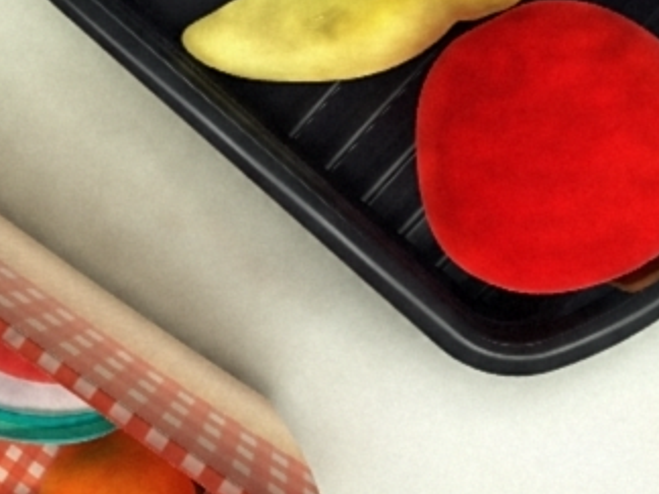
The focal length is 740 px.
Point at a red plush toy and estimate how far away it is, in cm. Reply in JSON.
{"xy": [607, 169], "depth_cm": 17.1}
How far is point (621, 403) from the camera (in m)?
0.26
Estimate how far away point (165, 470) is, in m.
0.25
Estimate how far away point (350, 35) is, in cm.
21.5
